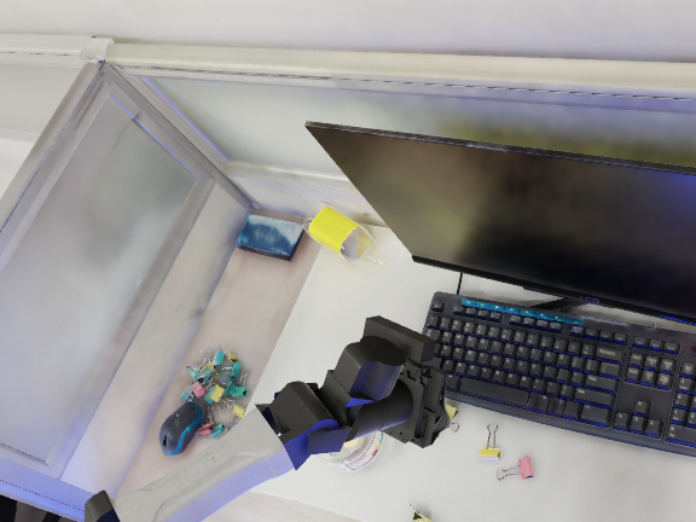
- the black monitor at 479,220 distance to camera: 100.4 cm
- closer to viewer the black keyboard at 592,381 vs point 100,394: The black keyboard at 592,381
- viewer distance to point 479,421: 114.9 cm
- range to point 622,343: 107.2 cm
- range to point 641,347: 105.9 cm
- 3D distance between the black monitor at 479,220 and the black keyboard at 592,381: 26.2 cm
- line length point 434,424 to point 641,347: 27.7 cm
